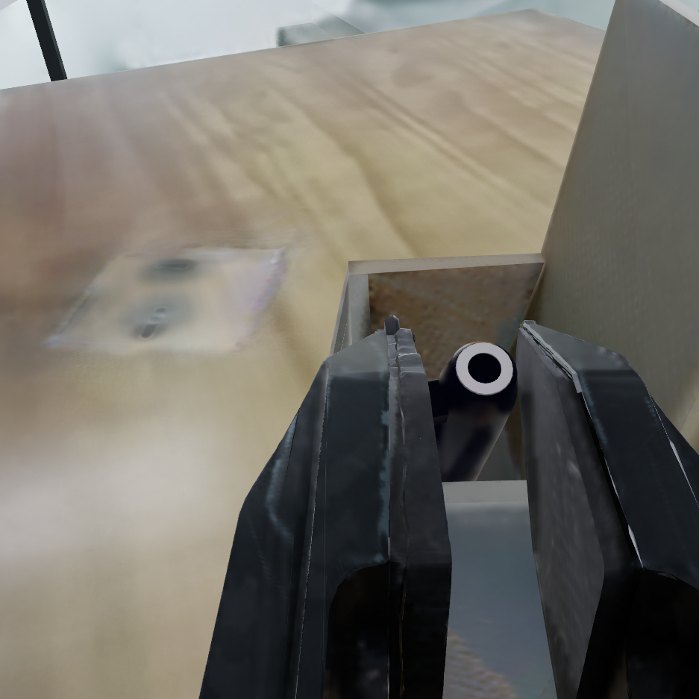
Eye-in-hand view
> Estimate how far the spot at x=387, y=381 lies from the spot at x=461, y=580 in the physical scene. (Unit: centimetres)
6.4 centimetres
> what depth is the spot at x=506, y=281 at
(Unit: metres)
0.175 metres
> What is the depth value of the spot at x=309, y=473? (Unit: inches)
2.7 inches
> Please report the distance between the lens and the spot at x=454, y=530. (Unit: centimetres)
11.8 centimetres
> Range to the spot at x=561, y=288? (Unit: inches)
6.3 inches
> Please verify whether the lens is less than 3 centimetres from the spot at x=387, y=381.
no
